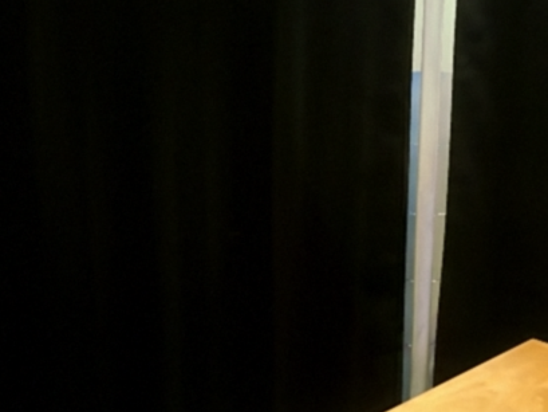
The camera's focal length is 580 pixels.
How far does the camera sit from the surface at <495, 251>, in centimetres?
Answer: 77.8cm
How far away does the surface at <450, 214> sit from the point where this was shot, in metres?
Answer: 0.855m
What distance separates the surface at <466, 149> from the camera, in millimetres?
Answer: 851mm
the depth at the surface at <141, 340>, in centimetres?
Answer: 65.8cm
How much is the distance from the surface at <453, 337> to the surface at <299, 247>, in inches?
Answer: 10.4in
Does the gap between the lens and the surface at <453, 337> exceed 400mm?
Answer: Yep
